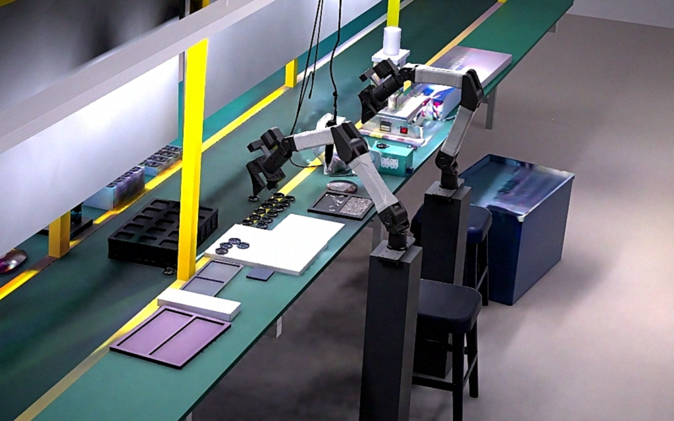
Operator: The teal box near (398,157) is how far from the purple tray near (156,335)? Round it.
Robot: The distance is about 155 cm.
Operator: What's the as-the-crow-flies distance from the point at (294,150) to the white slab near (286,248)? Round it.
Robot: The distance is about 38 cm.
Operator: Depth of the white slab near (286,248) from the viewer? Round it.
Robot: Approximately 468 cm.
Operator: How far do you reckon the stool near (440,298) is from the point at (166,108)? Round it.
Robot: Around 142 cm.
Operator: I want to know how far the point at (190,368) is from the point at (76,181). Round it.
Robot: Somewhere around 62 cm.
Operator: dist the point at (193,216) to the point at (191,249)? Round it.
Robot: About 11 cm apart.
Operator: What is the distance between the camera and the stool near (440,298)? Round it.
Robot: Roughly 511 cm from the viewpoint.
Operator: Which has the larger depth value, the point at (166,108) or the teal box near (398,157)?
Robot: The teal box near (398,157) is further away.
